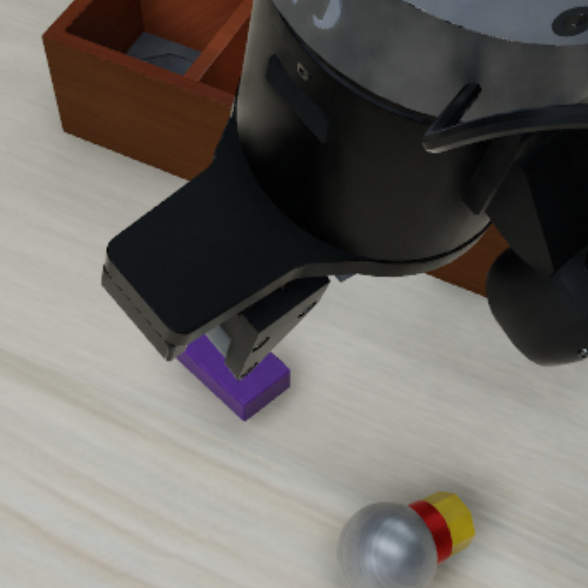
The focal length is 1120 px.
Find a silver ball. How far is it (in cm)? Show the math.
Pixel: (391, 569)
Edges: (335, 555), (451, 549)
Span in pixels = sqrt((451 - 335)^2 + (555 - 549)^2) = 116 px
Physical span: about 3.9 cm
Distance from the camera = focal length * physical span / span in pixels = 1120 * 3.9 / 116 = 37.7 cm
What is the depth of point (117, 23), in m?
0.478
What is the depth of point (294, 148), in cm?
22.5
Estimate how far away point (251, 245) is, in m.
0.243
